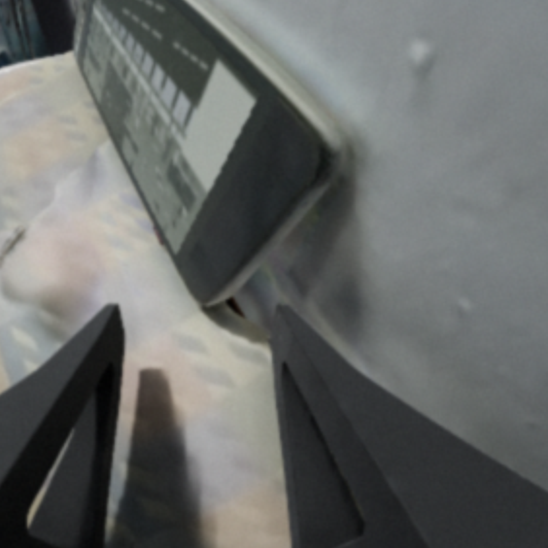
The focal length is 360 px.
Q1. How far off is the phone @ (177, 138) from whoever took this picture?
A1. Approx. 9.0 centimeters

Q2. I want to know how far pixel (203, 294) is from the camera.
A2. Approx. 10.3 centimeters

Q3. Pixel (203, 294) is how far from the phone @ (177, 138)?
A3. Approx. 4.5 centimeters

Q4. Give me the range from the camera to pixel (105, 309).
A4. Approx. 7.8 centimeters

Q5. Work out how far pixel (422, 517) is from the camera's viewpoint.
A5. Approx. 3.2 centimeters

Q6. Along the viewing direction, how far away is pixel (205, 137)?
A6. Approx. 8.1 centimeters

